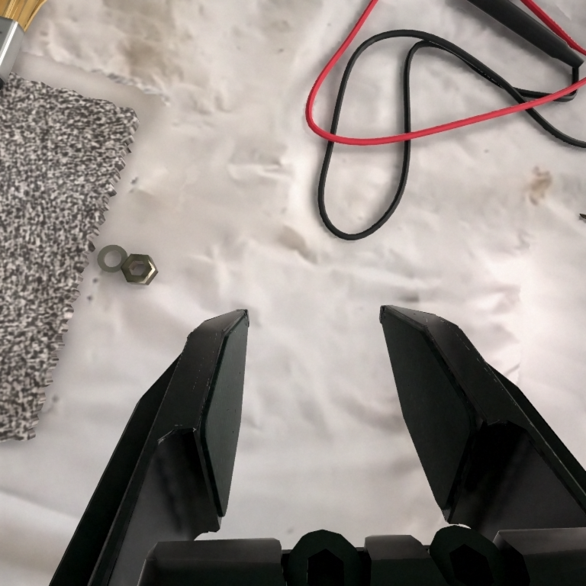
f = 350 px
What's the distance from my viewpoint to the small washer seen at (117,268)? I need it in mm.

158 millimetres.

Answer this for the image: the metal hex nut seen at (145,281) closer to the camera than the black test probe seen at (564,54)?

Yep.

Tell me the distance from the camera to the spot at pixel (207,339). I need it in mm.

71 millimetres.

Which is farther away in this picture, the spot at pixel (205,423) or the spot at pixel (416,362)?

The spot at pixel (416,362).

Guess how far the spot at pixel (17,398) is from the lens. I need it in mm.

144 millimetres.

quick q: the spot at pixel (316,133) under 360 millimetres from the cam?

Yep.

Let me know the depth of the spot at pixel (24,328). I need it in mm.

149 millimetres.

Give the depth of the spot at pixel (503,526) relative to the camera. I need it in mm.

57 millimetres.

